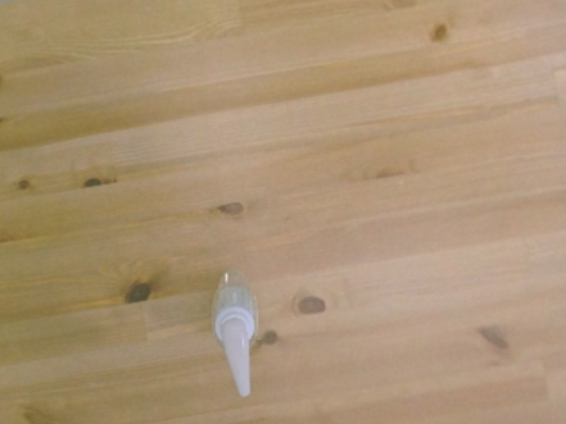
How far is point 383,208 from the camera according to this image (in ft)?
1.27

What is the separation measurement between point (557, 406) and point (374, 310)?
240mm

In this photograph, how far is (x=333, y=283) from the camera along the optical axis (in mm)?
362

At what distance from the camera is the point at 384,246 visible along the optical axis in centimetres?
37.9

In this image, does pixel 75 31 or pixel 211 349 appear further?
pixel 75 31

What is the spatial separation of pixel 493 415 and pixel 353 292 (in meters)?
0.22

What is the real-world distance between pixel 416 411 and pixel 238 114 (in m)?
0.40

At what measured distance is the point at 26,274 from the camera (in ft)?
1.00

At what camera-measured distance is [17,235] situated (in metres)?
0.31

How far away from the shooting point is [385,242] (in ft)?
1.25

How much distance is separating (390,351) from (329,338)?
0.07 m

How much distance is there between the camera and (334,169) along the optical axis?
386 millimetres

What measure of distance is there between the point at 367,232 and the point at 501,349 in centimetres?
20.5

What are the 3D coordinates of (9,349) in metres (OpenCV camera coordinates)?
(-0.312, 0.157, 0.286)

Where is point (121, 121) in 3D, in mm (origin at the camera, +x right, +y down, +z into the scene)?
(-189, -98, 356)

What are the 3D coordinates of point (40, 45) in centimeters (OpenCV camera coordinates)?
(-28.1, -18.4, 35.7)

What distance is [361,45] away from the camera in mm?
418

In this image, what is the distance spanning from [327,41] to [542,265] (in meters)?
0.36

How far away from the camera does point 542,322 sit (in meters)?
0.39
